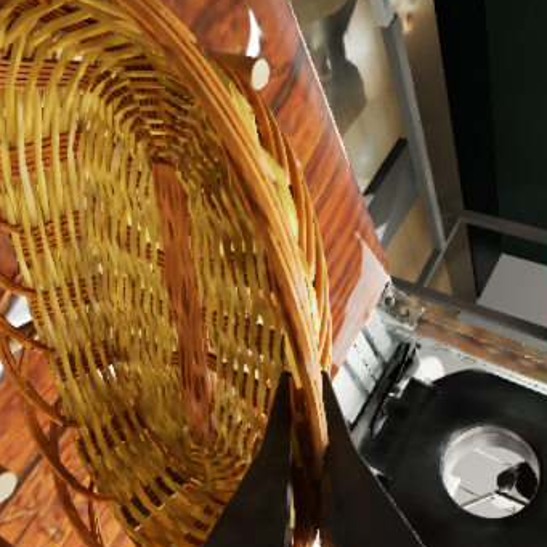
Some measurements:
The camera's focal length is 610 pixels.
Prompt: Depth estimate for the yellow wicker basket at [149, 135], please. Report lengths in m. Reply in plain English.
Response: The distance between the lens and the yellow wicker basket at [149, 135] is 0.177 m.

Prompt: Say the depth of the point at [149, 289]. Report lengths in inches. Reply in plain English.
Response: Seen from the camera, the point at [149, 289] lies at a depth of 8.3 in.

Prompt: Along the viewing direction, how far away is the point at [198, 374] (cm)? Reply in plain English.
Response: Looking through the camera, the point at [198, 374] is about 21.1 cm away.

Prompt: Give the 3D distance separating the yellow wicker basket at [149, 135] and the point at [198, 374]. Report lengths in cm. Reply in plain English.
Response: The Euclidean distance from the yellow wicker basket at [149, 135] to the point at [198, 374] measures 8.2 cm.

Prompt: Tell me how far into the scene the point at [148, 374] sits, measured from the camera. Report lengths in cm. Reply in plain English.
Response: The point at [148, 374] lies at roughly 23.4 cm from the camera.

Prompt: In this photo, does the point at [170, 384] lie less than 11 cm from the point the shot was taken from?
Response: Nope

